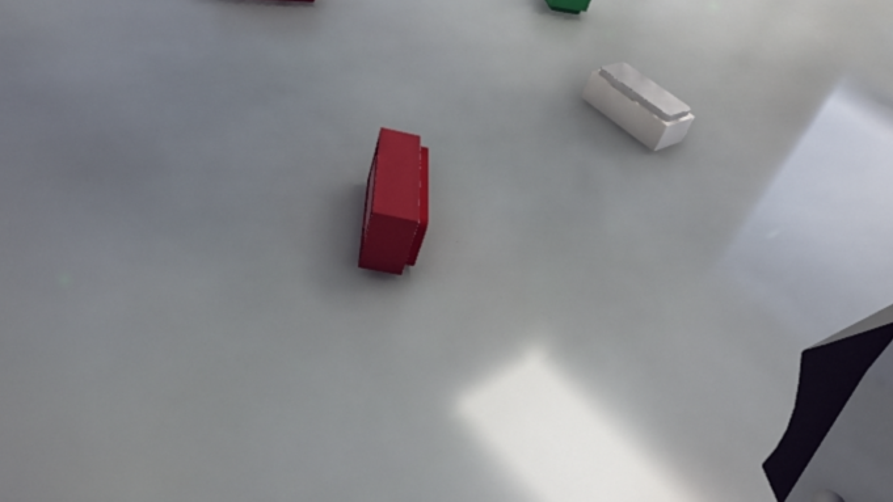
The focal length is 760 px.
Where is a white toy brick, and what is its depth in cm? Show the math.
Position in the image: (672, 119)
Endpoints: (593, 70), (683, 137)
Size in pixels = sqrt((683 - 593)**2 + (137 - 70)**2) = 112 px
Physical size ~ 7.1 cm
Depth = focal length * physical size / size in pixels = 760 * 7.1 / 112 = 48.2 cm
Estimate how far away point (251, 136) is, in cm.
37.6
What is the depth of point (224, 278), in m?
0.30
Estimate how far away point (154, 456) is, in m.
0.24
